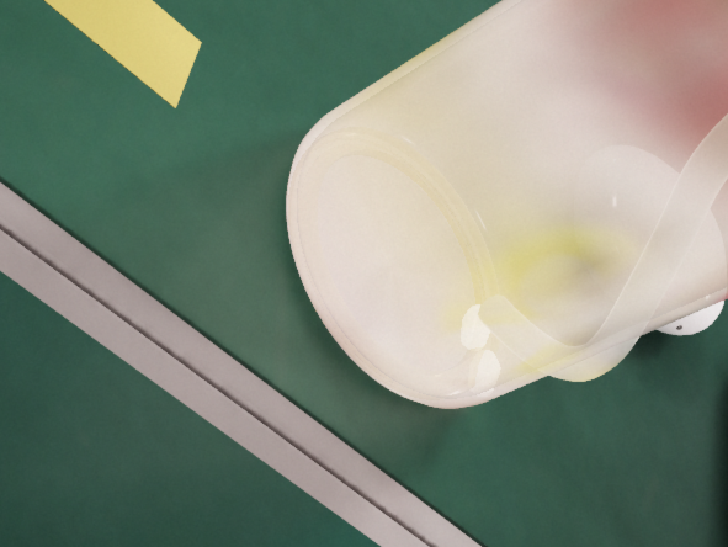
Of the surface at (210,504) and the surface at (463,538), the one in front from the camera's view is the surface at (210,504).
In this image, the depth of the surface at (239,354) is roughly 0.277 m.
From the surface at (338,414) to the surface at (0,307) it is 0.075 m.
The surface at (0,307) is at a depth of 0.242 m.
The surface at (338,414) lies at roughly 0.290 m from the camera.
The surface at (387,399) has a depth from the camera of 0.303 m.
